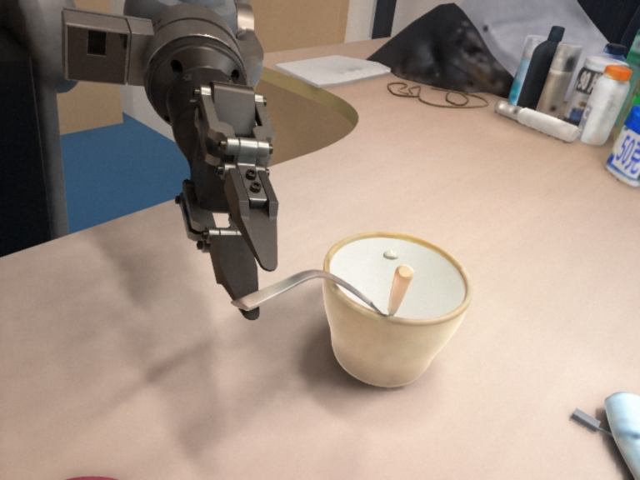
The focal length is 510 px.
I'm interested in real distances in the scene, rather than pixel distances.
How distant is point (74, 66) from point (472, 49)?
2.497ft

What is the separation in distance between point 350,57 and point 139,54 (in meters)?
0.747

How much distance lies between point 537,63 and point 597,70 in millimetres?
88

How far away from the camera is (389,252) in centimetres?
35.4

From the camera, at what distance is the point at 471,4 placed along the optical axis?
98.4 cm

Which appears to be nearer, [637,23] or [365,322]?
[365,322]

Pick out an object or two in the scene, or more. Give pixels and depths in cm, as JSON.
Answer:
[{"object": "spoon", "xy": [247, 302], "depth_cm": 24.6}, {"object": "flat white slab", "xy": [347, 67], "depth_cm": 98.0}, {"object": "white bottle", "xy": [607, 94], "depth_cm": 72.3}, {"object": "beige bottle", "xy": [566, 52], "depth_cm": 76.3}, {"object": "black cloth", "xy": [467, 66], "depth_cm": 92.4}]

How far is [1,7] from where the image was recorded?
52.8 cm

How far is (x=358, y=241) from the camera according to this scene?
344mm

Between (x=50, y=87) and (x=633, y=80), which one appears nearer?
(x=50, y=87)

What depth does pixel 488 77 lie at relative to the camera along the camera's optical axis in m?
0.916

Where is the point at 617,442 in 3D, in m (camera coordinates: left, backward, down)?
(-0.175, -0.297, 0.119)

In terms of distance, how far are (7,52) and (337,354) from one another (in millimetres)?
451

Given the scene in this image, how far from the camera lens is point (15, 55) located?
0.504 m

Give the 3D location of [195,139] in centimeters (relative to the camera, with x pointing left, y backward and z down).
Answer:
(7.8, -31.6, -6.3)

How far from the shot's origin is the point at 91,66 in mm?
356

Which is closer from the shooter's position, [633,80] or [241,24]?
[241,24]

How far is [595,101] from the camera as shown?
737 mm
